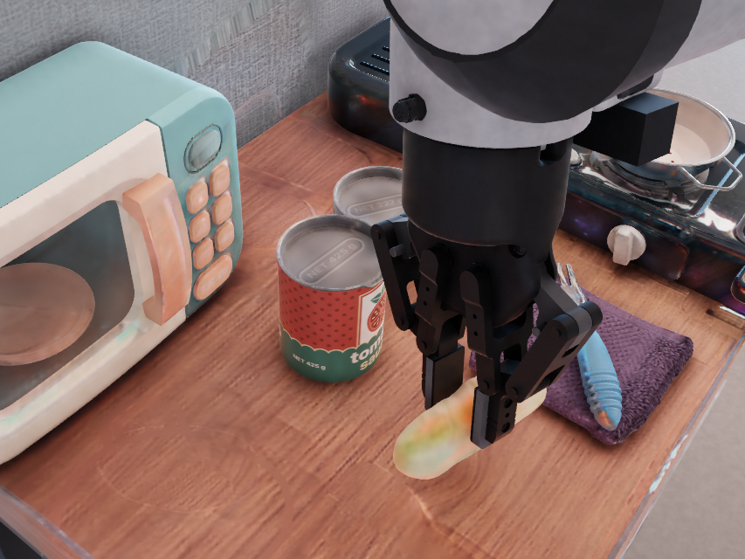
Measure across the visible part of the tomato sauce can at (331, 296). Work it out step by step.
True size ~ 10.3 cm
Edges: (328, 214), (335, 382)
Size in pixels = sqrt((335 - 328)**2 + (382 - 214)**2) = 168 px
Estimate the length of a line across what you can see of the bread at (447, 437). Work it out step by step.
True size ~ 3.2 cm
Edges: (427, 409), (463, 459)
Size in pixels = sqrt((463 - 427)**2 + (459 - 409)**2) = 62 px
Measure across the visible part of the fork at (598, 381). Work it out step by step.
True size ~ 2.2 cm
Edges: (583, 387), (616, 376)
Size in pixels = sqrt((616 - 583)**2 + (387 - 376)**2) = 35 px
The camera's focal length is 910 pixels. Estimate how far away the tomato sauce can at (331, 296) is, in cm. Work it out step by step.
Distance = focal length * true size / size in pixels = 910 * 10.3 / 168 = 55.8 cm
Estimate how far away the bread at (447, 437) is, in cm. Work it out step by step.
Distance = focal length * true size / size in pixels = 910 * 3.2 / 62 = 47.0 cm
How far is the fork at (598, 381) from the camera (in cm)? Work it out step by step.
Distance = focal length * true size / size in pixels = 910 * 2.2 / 35 = 57.2 cm
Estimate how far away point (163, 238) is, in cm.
50.2
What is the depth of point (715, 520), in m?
1.33
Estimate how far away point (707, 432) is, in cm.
144.0
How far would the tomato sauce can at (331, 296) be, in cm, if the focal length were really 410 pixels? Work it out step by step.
Distance = focal length * true size / size in pixels = 410 * 10.3 / 168 = 25.1 cm
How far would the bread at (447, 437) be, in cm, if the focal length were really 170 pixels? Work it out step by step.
Distance = focal length * true size / size in pixels = 170 * 3.2 / 62 = 8.8 cm
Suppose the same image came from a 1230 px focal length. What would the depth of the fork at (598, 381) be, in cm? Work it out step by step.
Distance = focal length * true size / size in pixels = 1230 * 2.2 / 35 = 77.3 cm
